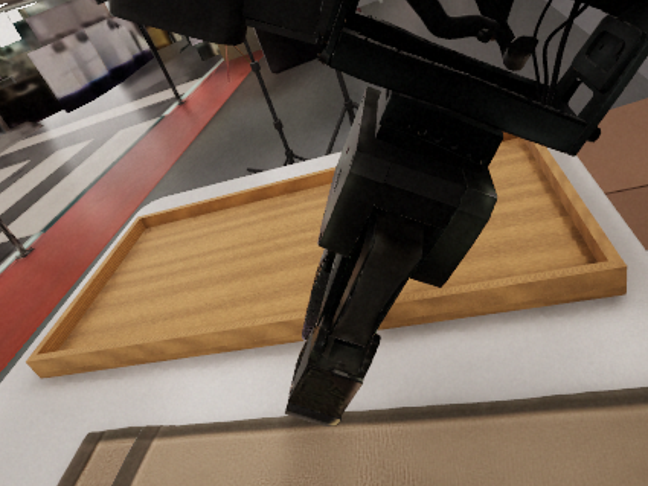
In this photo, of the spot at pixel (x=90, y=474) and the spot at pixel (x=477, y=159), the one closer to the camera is the spot at pixel (x=477, y=159).
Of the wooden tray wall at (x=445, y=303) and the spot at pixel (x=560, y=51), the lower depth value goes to the spot at pixel (x=560, y=51).
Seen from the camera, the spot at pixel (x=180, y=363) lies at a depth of 41cm.
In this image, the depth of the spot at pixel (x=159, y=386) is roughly 40cm.
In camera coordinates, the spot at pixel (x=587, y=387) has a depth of 28cm.
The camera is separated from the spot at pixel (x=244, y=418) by 34cm.
